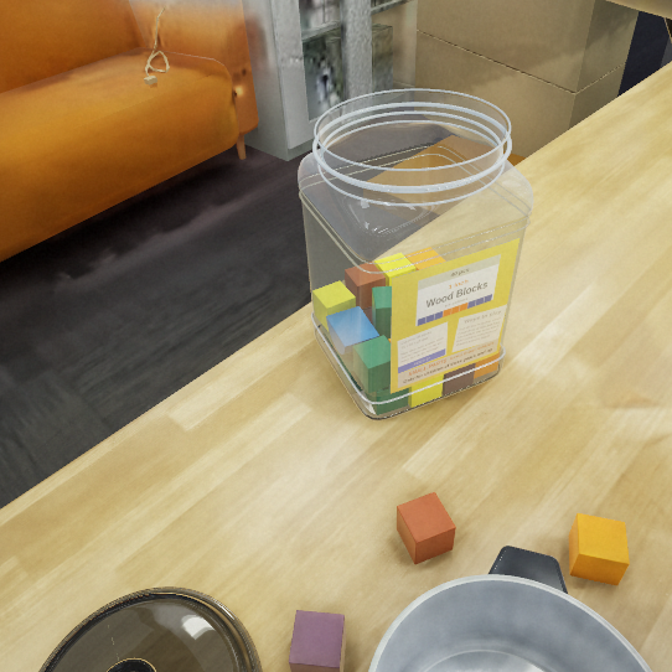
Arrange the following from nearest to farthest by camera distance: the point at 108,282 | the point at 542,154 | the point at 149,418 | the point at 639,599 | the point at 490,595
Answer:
1. the point at 490,595
2. the point at 639,599
3. the point at 149,418
4. the point at 542,154
5. the point at 108,282

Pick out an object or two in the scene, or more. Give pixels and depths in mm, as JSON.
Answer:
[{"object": "clear jar", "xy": [451, 190], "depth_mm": 326}, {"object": "purple cube", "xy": [308, 661], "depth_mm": 296}, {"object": "red brown cube", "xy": [415, 525], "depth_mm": 346}, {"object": "orange cube", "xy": [601, 553], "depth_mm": 329}]

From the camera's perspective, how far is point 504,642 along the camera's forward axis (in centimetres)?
31.8

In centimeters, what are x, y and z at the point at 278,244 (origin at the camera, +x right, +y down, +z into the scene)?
(-19.0, -29.9, 193.9)

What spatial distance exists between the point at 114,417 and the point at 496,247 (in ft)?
4.15

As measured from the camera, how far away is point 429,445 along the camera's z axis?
41.9 cm

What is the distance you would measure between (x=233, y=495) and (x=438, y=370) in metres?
0.16

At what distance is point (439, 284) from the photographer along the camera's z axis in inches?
14.34

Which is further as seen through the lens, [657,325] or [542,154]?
[542,154]

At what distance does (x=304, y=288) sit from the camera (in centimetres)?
176.1

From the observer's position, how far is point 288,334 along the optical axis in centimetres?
51.1

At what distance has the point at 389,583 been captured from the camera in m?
0.35

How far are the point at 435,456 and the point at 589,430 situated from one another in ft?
0.36

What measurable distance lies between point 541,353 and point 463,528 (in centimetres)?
17.1

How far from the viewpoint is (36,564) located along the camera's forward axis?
0.37m

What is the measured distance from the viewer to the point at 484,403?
444mm

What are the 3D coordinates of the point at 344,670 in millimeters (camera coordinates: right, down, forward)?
(4, 174, 317)

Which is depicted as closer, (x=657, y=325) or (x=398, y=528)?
(x=398, y=528)
